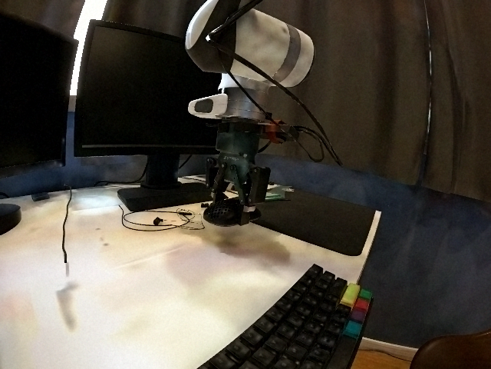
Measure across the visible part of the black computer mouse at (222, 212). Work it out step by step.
Real span ≈ 6.1 cm
Edge pixels: (203, 212), (238, 212)
Span in pixels = 238 − 203 = 35 px
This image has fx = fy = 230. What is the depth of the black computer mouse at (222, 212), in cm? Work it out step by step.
Depth = focal length × real span ÷ span in pixels = 230 × 6.1 ÷ 35 = 40.1 cm
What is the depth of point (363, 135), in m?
0.773
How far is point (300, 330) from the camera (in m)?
0.185
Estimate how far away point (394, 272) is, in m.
0.795
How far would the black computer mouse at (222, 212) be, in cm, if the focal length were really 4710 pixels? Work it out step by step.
Depth = focal length × real span ÷ span in pixels = 4710 × 6.1 ÷ 35 = 820.9 cm
